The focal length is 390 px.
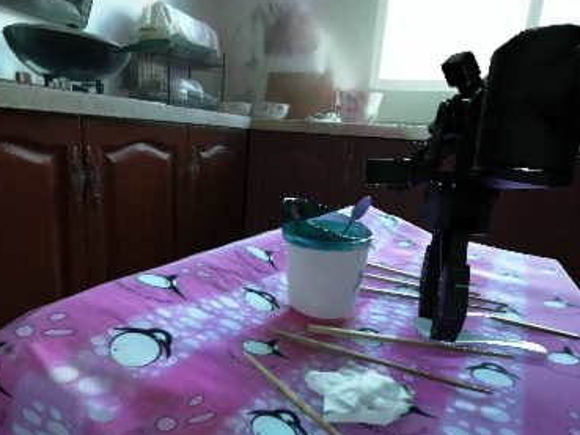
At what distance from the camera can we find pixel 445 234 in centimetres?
45.0

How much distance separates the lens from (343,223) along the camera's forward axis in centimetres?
58.7

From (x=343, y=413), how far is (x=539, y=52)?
33.0cm

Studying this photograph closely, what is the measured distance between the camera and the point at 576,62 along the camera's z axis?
0.943ft

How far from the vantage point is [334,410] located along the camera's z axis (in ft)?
1.06

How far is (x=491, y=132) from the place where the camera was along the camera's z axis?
332 mm

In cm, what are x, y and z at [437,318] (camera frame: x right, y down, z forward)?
(16.5, 11.3, 43.5)

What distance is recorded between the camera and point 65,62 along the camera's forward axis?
1.10 m

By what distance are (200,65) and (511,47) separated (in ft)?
6.32

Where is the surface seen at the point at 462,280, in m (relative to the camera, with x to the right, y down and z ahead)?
(0.186, 0.068, 0.420)

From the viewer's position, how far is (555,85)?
293mm

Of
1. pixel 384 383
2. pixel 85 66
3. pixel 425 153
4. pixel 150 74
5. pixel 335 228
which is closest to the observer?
pixel 384 383

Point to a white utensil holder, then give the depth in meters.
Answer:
(312, 267), 0.493 meters

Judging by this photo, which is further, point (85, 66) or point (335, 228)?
point (85, 66)

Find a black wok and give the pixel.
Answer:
(47, 43)

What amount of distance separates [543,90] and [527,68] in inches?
0.95

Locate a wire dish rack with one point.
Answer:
[187,38]

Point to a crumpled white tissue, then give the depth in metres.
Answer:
[360,402], 0.333 metres

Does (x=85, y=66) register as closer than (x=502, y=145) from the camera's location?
No

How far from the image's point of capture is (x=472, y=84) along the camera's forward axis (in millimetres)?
654

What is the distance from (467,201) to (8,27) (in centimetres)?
129.4
